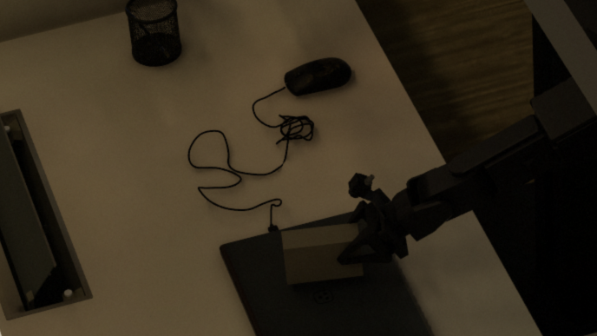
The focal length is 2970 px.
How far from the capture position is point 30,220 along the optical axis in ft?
15.246

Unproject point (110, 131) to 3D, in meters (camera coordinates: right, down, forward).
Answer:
(-0.309, -0.060, 4.881)

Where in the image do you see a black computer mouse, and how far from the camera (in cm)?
(294,81), 491.5 cm

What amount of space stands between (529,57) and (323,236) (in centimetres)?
191.1

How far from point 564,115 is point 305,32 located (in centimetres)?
81.9

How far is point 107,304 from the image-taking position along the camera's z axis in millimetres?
4558

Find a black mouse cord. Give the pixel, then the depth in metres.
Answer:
(289, 131), 4.789 metres

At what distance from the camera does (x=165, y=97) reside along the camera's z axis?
16.202 ft

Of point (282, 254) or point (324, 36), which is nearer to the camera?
point (282, 254)

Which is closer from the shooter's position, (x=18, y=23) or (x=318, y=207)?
(x=318, y=207)

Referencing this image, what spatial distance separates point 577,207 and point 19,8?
102.3 centimetres

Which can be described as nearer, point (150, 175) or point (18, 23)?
point (150, 175)

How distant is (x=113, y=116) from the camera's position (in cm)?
491.0

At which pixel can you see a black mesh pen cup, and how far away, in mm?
[155, 58], 4994 mm

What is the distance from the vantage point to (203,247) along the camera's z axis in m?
4.642

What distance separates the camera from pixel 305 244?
445.3cm

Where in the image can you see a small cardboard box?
(309, 247)

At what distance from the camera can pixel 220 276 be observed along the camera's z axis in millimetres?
4588

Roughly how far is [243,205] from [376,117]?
0.967 ft

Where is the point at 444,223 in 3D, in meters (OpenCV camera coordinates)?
(0.229, 0.087, 4.644)

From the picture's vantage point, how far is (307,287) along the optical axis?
452.0 cm
